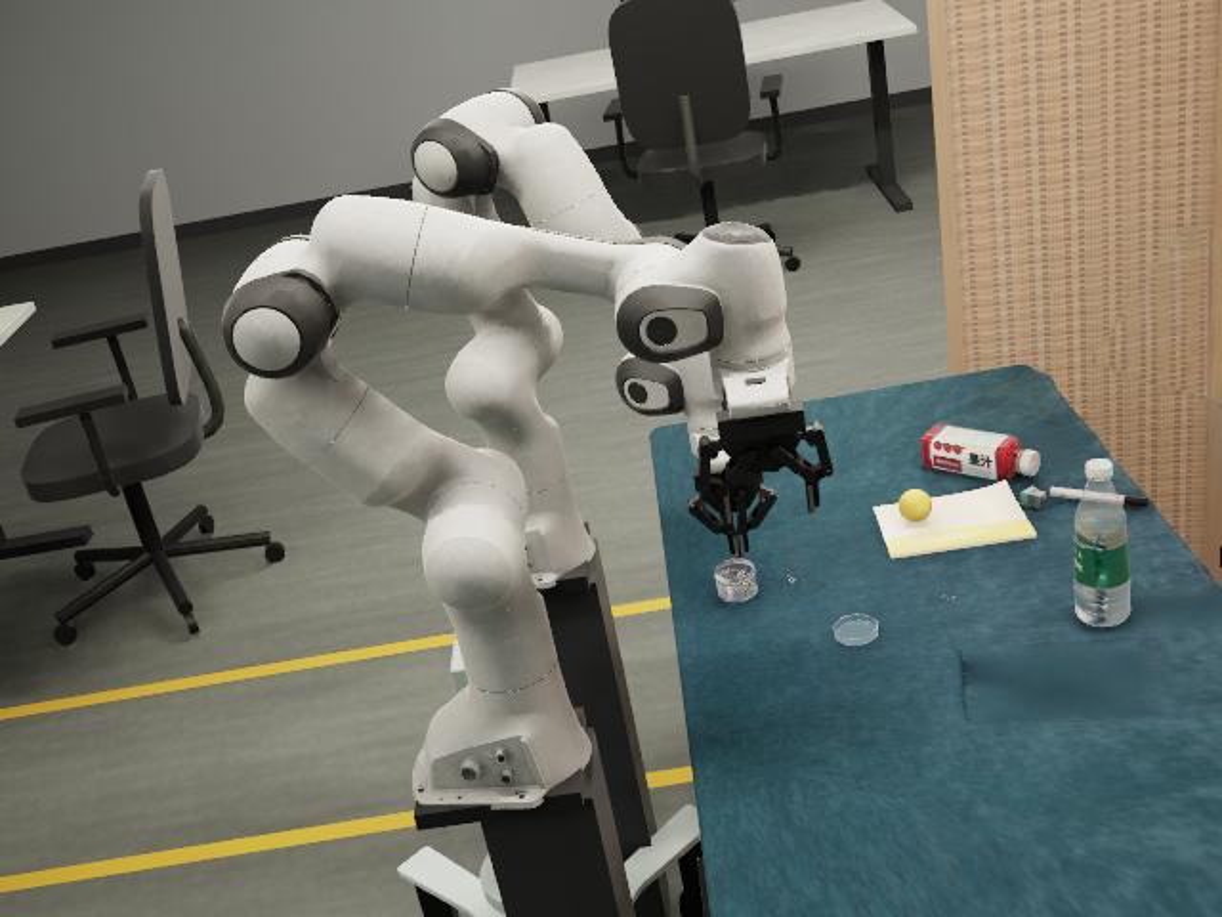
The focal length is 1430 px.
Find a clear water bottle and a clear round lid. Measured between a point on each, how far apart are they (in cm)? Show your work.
Clear water bottle: pixel (1098, 570), depth ≈ 178.7 cm
Clear round lid: pixel (858, 635), depth ≈ 190.8 cm
Difference across the image ≈ 29.6 cm
Depth difference = 190.8 − 178.7 = 12.1 cm
Straight-line distance = √(difference across the image² + depth difference²) = √(29.6² + 12.1²) = 32.0 cm
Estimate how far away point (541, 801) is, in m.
1.689
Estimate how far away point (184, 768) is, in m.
3.207
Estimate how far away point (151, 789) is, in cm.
315.6
